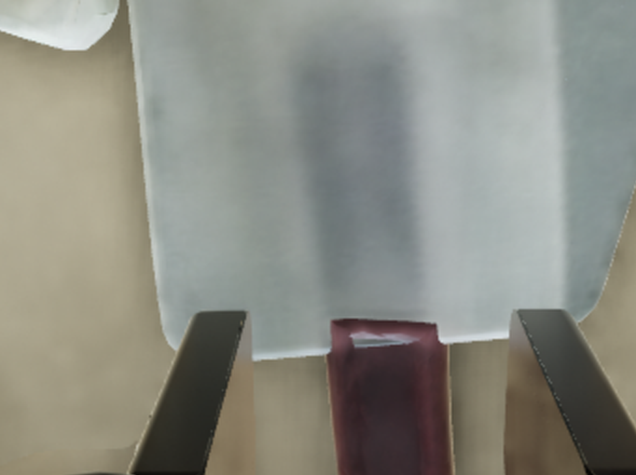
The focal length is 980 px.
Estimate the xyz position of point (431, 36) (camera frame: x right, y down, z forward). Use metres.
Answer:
(0.014, -0.025, 0.122)

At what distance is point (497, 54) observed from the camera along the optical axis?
12.2 cm

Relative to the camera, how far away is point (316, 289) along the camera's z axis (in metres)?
0.134

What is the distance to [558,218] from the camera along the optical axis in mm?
127

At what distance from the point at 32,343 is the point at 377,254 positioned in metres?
0.057

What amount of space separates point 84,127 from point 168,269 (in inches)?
0.90

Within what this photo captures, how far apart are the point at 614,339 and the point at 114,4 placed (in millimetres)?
82

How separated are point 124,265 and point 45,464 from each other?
0.210 ft

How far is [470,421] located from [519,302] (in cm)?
2.5

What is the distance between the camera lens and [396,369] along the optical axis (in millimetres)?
137

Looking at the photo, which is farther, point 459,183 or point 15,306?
point 15,306

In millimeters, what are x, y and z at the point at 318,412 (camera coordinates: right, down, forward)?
(0, 27, 150)

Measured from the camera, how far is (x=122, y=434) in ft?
0.509

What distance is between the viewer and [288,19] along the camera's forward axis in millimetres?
123

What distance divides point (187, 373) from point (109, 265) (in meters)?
0.056

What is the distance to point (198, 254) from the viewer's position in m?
0.134

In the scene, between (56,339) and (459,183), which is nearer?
(459,183)

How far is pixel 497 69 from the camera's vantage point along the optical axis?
122mm

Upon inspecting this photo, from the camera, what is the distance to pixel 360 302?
13.4 centimetres

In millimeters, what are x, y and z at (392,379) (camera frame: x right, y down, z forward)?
(10, 20, 137)

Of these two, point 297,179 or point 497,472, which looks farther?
point 497,472
